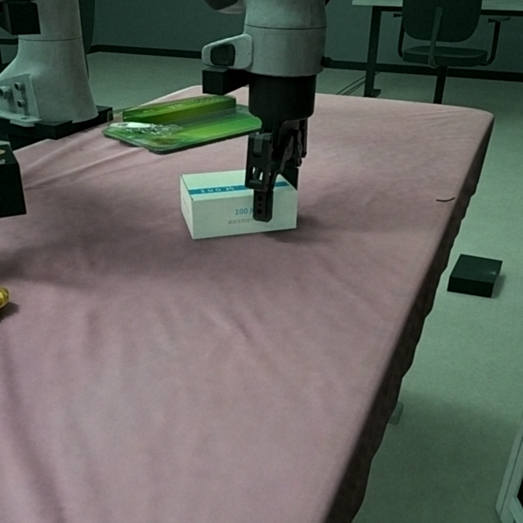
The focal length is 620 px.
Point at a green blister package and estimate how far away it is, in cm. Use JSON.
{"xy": [180, 117], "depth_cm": 116.1}
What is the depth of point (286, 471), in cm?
40.2
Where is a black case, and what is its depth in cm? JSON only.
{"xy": [476, 268], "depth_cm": 216.5}
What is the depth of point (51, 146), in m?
1.070
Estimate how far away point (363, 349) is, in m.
0.525
